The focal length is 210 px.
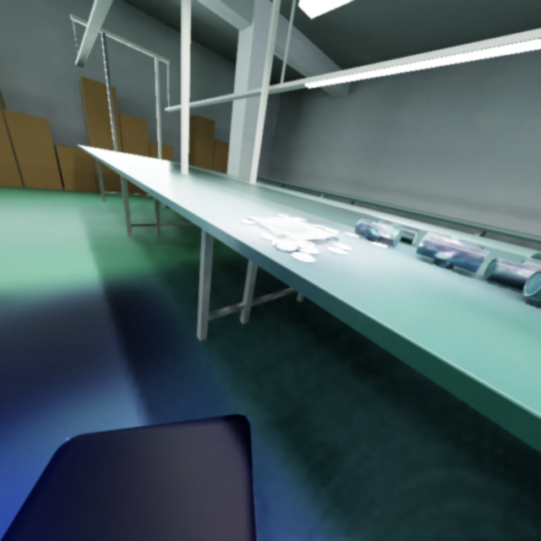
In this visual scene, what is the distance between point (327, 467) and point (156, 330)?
3.323 feet

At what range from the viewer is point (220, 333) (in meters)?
1.249

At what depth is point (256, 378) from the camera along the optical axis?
3.351ft

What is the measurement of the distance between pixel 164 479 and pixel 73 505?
109 mm

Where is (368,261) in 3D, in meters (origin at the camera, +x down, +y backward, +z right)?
(-0.017, -0.399, 0.186)

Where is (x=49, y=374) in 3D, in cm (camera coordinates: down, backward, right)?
(42.5, -86.9, -90.8)

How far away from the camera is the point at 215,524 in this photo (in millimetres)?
291

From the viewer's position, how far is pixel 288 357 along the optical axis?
1172mm

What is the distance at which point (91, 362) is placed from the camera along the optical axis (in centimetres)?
94.7

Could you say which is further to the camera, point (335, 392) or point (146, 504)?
point (335, 392)

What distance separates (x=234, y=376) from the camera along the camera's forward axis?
1009 millimetres

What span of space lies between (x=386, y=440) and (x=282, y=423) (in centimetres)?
43.4

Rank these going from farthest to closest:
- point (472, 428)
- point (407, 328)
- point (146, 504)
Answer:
point (472, 428) > point (146, 504) > point (407, 328)

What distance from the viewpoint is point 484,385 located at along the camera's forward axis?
0.164m

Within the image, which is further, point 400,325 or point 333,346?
point 333,346

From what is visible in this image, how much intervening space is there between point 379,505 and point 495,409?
2.801 feet

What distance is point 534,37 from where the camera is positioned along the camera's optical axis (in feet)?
2.746
